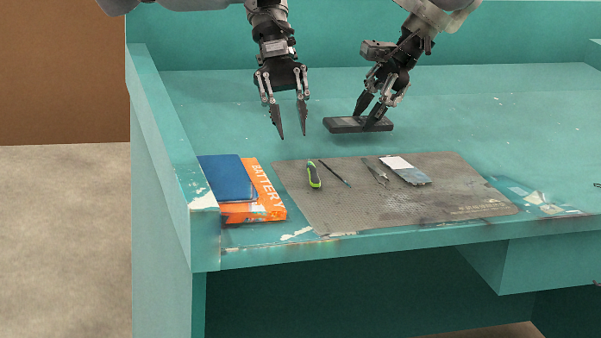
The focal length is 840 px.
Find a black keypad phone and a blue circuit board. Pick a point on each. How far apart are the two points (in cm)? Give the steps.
Black keypad phone: pixel (354, 126), depth ~ 151.6 cm
Blue circuit board: pixel (403, 167), depth ~ 144.6 cm
Gap in the image plane ~ 11.1 cm
Depth gap = 151.6 - 144.6 = 7.0 cm
Distance = sqrt(gap in the image plane**2 + depth gap**2) = sqrt(11.1**2 + 7.0**2) = 13.1 cm
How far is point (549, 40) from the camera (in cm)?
211.8
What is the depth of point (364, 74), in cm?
192.4
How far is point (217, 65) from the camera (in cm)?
185.9
